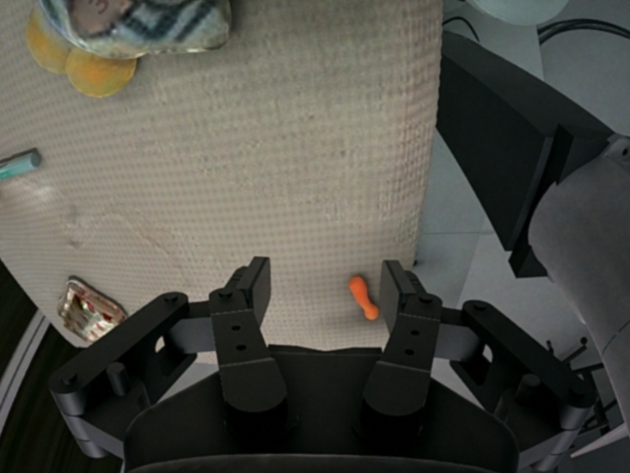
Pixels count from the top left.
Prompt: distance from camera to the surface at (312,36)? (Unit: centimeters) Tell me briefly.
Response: 21 cm.

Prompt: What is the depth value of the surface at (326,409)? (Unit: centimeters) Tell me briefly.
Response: Looks like 7 cm.

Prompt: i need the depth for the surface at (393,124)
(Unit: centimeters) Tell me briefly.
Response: 25 cm from the camera.

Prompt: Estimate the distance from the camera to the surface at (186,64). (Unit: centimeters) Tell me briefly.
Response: The surface at (186,64) sits about 23 cm away.

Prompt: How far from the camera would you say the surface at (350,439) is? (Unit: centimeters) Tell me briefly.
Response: Roughly 6 cm.

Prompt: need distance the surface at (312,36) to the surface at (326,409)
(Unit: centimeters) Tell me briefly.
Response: approx 23 cm

